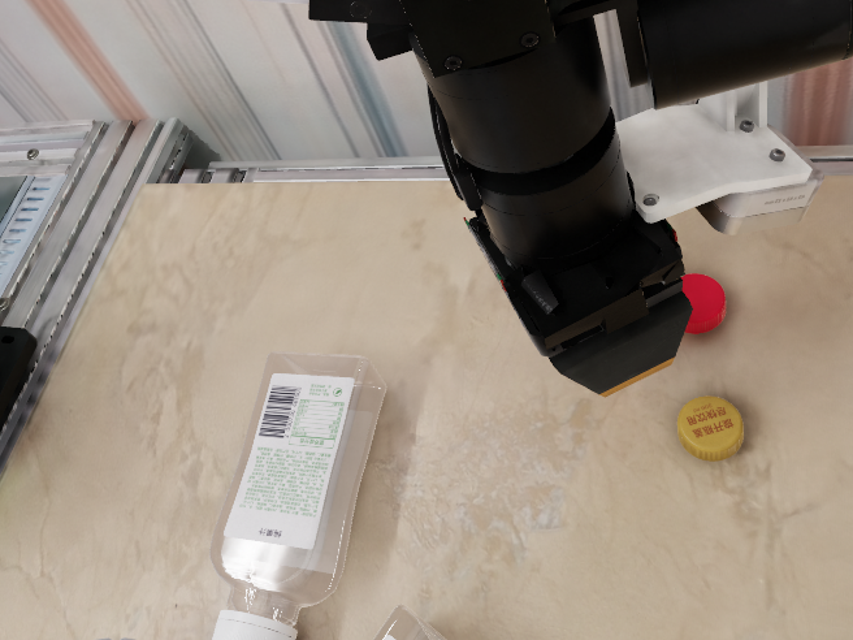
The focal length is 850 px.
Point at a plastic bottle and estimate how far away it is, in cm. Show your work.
Position in the image: (306, 431)
Edge pixels: (235, 472), (354, 505)
Size in the image = √((354 − 235)² + (505 − 472)²) = 123 px
True size ≈ 6.6 cm
Distance = focal length × true size ÷ size in the image = 850 × 6.6 ÷ 123 = 45.6 cm
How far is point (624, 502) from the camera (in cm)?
41.5
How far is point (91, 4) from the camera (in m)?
0.627
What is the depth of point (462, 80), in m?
0.260
